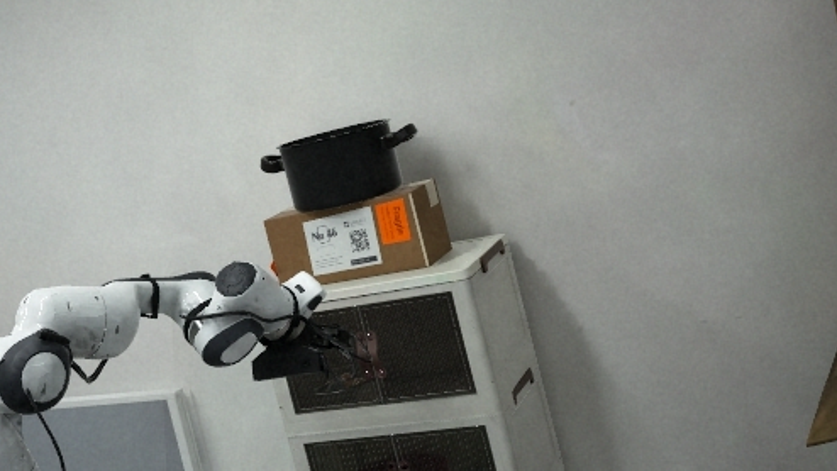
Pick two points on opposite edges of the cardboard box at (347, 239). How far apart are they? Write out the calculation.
Actual size ≈ 35.9 cm
Endpoints: (273, 255), (445, 219)
Size in pixels = √((445 - 273)² + (255 - 219)²) = 176 px
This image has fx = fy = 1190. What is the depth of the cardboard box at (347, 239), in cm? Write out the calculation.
Distance from the camera = focal length · actual size / size in pixels = 1190 · 35.9 / 176 = 242.7 cm
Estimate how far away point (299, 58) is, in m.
2.651
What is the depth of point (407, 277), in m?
2.268
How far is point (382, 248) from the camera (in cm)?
234.8
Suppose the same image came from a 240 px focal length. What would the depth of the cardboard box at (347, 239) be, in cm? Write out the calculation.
Distance from the camera = focal length · actual size / size in pixels = 240 · 35.9 / 176 = 49.0 cm
